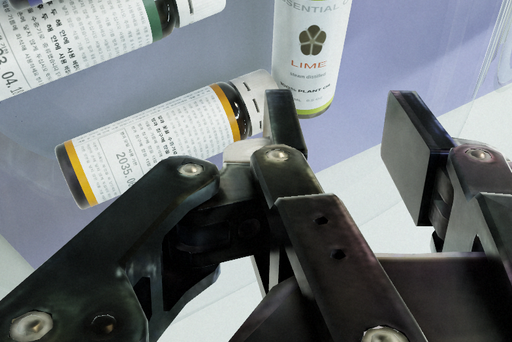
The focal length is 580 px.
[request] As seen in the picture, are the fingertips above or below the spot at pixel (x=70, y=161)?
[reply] Above
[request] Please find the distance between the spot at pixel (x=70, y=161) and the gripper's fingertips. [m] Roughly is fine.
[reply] Roughly 0.08 metres
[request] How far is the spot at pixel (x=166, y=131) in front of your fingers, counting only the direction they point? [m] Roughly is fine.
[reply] Roughly 0.02 metres
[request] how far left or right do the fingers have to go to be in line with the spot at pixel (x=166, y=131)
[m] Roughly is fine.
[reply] Left: 0.05 metres
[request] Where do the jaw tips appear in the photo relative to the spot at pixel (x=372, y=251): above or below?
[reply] Above
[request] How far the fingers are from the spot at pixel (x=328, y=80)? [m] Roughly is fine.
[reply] Roughly 0.03 metres
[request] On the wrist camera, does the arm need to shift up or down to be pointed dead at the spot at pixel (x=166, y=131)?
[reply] Down
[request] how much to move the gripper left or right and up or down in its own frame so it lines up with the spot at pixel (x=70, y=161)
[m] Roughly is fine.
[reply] Left: 0.08 metres, then down: 0.02 metres
